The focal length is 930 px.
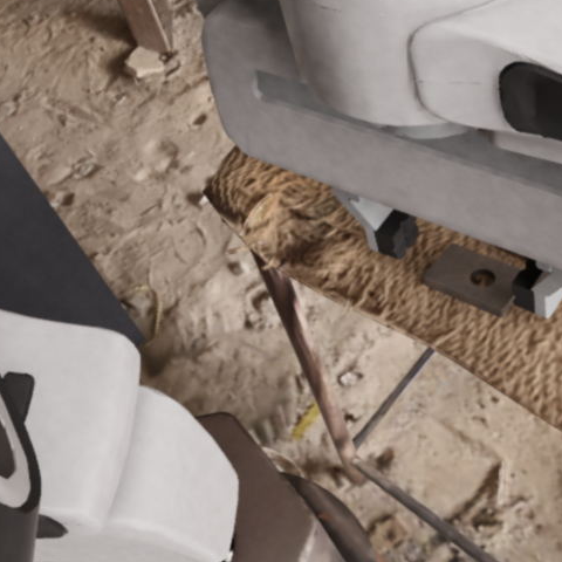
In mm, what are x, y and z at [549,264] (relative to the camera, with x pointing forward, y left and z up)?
(318, -93, 6)

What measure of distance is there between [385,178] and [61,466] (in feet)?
0.502

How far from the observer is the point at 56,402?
0.283m

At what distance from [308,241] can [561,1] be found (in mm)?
209

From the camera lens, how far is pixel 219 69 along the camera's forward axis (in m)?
0.354

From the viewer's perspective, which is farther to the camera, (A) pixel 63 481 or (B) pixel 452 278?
(B) pixel 452 278

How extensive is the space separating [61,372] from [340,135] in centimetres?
13.0

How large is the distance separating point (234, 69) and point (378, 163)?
0.212 ft

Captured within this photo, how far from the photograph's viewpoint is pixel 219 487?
336mm

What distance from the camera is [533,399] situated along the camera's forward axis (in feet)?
1.181

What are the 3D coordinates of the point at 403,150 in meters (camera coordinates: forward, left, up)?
(0.321, -0.042, 0.045)

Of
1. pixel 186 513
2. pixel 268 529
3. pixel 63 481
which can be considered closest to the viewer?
pixel 63 481

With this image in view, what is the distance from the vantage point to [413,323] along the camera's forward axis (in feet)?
1.286

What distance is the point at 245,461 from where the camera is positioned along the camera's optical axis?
439 mm

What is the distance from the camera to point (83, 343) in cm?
29.6

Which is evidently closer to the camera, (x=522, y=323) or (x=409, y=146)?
(x=409, y=146)

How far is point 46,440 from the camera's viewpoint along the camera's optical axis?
277 millimetres

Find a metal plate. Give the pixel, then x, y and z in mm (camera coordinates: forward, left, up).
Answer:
[457,266], at (397, -76, 6)
